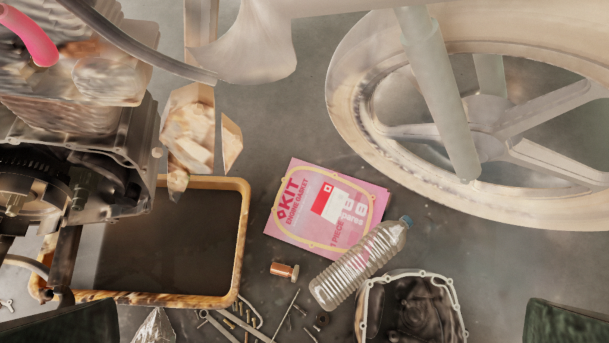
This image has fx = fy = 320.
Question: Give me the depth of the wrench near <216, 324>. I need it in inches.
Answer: 28.0

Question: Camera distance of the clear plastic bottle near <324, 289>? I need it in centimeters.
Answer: 67.1

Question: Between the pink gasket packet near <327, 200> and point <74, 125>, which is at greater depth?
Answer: pink gasket packet near <327, 200>

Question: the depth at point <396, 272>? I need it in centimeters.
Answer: 69.4

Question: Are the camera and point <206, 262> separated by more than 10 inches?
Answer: yes

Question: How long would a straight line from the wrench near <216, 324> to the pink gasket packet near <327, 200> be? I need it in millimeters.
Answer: 382

